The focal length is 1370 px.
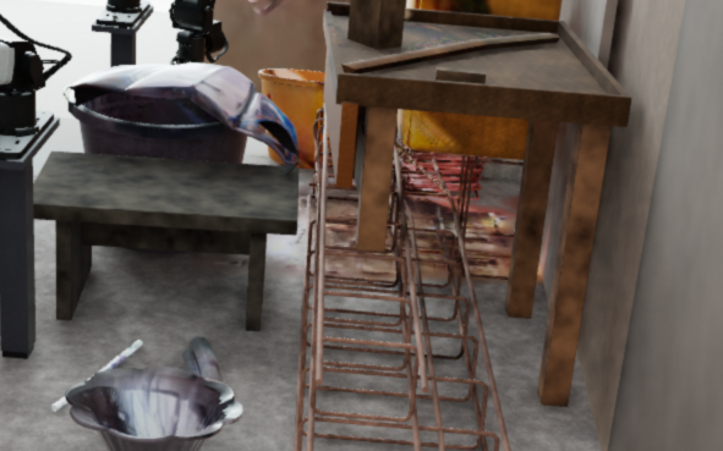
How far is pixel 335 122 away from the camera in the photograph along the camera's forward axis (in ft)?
6.50

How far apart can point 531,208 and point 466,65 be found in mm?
329

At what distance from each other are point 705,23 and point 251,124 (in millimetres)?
938

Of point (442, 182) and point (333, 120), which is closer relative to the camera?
point (333, 120)

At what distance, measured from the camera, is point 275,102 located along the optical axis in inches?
115.71

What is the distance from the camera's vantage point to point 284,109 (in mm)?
2932

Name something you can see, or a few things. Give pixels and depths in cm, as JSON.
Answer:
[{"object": "low bench", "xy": [65, 183], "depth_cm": 219.4}, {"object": "grey flower pot", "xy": [141, 427], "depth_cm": 184.0}, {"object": "rusty rebar grid", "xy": [321, 319], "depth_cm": 174.0}, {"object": "rectangular block", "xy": [378, 32], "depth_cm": 208.1}, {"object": "brown wooden furniture", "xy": [362, 108], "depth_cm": 220.9}, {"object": "wooden plank", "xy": [420, 56], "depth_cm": 202.1}]

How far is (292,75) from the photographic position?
121.60 inches

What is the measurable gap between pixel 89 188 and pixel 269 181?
0.30 meters

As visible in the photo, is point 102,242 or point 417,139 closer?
point 102,242

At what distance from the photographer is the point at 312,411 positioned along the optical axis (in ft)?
5.63

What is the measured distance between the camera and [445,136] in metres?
2.40

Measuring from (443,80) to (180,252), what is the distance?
0.74 m

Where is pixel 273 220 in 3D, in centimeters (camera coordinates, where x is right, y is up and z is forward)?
(-13.6, 0.7, 212.3)

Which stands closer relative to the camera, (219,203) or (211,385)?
(211,385)

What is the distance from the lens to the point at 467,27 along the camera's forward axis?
89.89 inches

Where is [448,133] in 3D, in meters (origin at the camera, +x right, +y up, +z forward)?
(0.151, 0.159, 2.396)

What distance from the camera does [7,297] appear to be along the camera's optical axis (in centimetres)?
202.0
